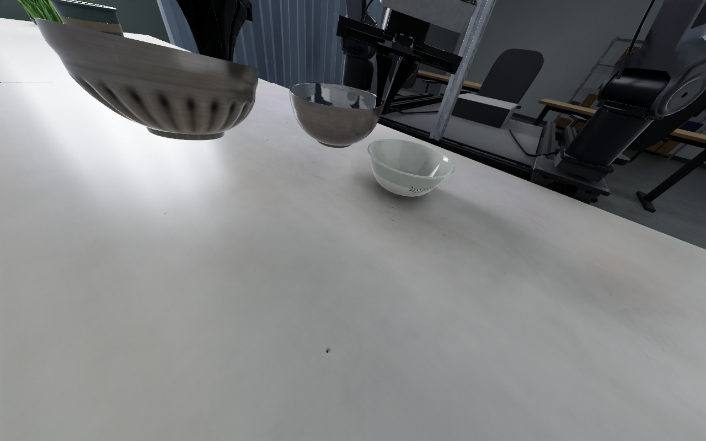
i need the depth for the steel bowl at [324, 108]
Spell it out.
Two hundred fifty-nine millimetres.
Estimate the distance between the camera and the point at [448, 306]. Spell it out.
One hundred eighty-seven millimetres.
please estimate depth for the pale green bowl at [411, 159]
Spell it out.
Three hundred sixty-five millimetres.
How far from the camera would you say the point at [372, 299] is? Spell it out.
One hundred eighty-two millimetres.
Camera-to-point at [401, 304] range? Spell it out.
One hundred eighty-two millimetres.
Give me the depth of the point at [215, 174]. Spell it out.
Two hundred ninety millimetres.
Distance between the pale green bowl at [411, 159] and the point at [372, 299] please
Spell it out.
Two hundred seventy millimetres.
What is the direct line distance between the point at [448, 306] and the point at [215, 174]? Spell it out.
Three hundred thirty-one millimetres.
